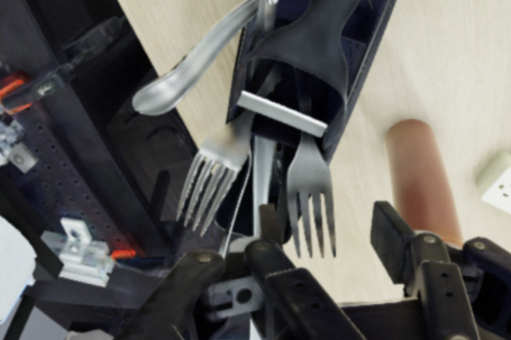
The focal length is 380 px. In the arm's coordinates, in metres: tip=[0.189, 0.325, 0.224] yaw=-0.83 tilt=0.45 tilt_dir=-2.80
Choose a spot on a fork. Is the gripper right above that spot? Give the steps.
Fork: at (316, 175)
Going straight down, the gripper lands at: (326, 62)
Gap right in the picture ≈ -0.004 m
Gap up in the picture ≈ -0.013 m
Picture right, in the arm's axes = (cos(yaw), sin(yaw)) = (cos(-0.83), sin(-0.83)) = (0.675, -0.738)
Picture up, in the arm's axes = (-sin(yaw), cos(yaw)) = (0.738, 0.675)
Move = gap right · picture right + gap up · picture up = -0.004 · (0.675, -0.738) + (-0.013) · (0.738, 0.675) = (-0.012, -0.006) m
Target = tip + move = (0.189, 0.325) + (-0.012, -0.006) = (0.177, 0.319) m
Distance to move = √((-0.012)² + (-0.006)²) = 0.013 m
Lined up (within 0.02 m)? 0.013 < 0.02, so yes
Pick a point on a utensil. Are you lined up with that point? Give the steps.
Utensil: at (158, 89)
Going straight down, the gripper lands at: (326, 62)
Gap right in the picture ≈ -0.073 m
Gap up in the picture ≈ 0.052 m, after correcting for the viewing angle (in raw pixels, the point is below the landing spot)
Picture right, in the arm's axes = (cos(yaw), sin(yaw)) = (cos(-0.83), sin(-0.83)) = (0.675, -0.738)
Picture up, in the arm's axes = (-sin(yaw), cos(yaw)) = (0.738, 0.675)
Move = gap right · picture right + gap up · picture up = -0.073 · (0.675, -0.738) + 0.052 · (0.738, 0.675) = (-0.011, 0.089) m
Target = tip + move = (0.189, 0.325) + (-0.011, 0.089) = (0.178, 0.414) m
Distance to move = √((-0.011)² + 0.089²) = 0.090 m
Lined up (within 0.02 m)? 0.090 ≥ 0.02, so no
